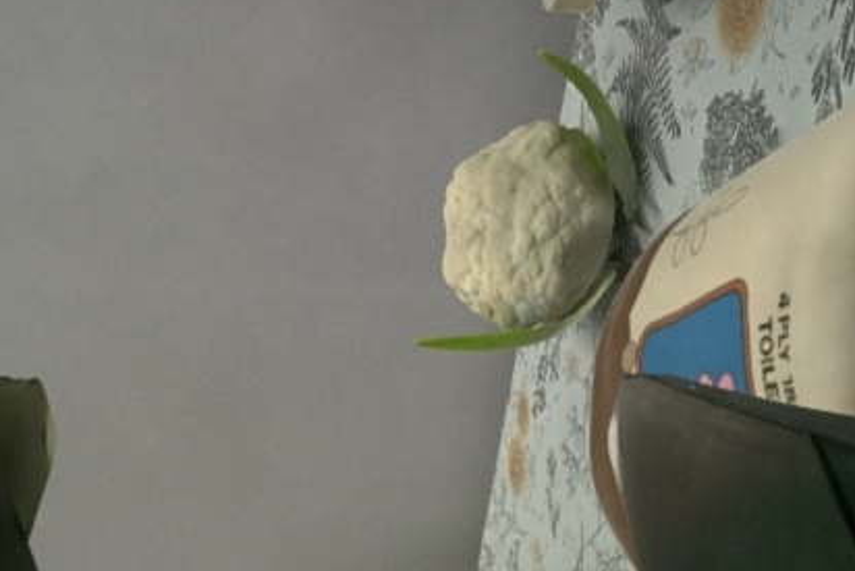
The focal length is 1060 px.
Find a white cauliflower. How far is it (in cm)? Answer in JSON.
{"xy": [555, 229], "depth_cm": 49.6}
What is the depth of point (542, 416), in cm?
66.2
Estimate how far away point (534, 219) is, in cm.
49.7
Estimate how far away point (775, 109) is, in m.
0.389
